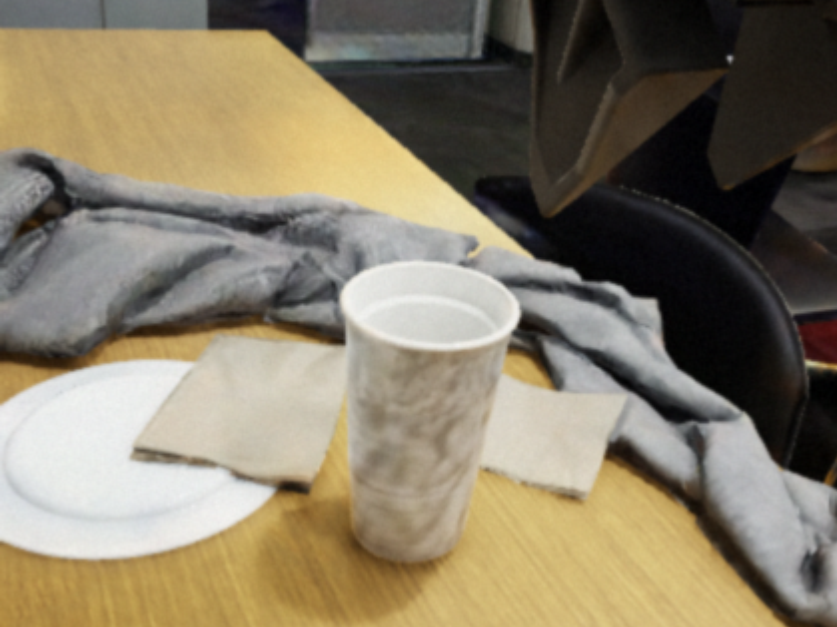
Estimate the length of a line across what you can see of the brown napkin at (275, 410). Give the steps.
True size: about 10.6 cm
Endpoints: (172, 390), (337, 422)
Size in pixels = sqrt((337 - 172)^2 + (422 - 390)^2) = 168 px
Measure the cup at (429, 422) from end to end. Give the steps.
True size: about 16.2 cm
Endpoints: (429, 261), (429, 560)
Size in pixels = 560 - 261 = 299 px
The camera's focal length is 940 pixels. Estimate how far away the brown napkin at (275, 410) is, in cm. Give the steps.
Distance from the camera = focal length * true size / size in pixels = 940 * 10.6 / 168 = 59.3 cm
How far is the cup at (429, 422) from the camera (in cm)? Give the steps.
Distance from the camera = focal length * true size / size in pixels = 940 * 16.2 / 299 = 50.9 cm
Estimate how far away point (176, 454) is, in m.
0.539
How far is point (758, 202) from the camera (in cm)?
137.1
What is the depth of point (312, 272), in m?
0.720
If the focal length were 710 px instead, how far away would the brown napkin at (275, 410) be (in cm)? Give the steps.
Distance from the camera = focal length * true size / size in pixels = 710 * 10.6 / 168 = 44.8 cm
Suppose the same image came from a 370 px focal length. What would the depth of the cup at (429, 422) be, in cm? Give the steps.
Distance from the camera = focal length * true size / size in pixels = 370 * 16.2 / 299 = 20.0 cm
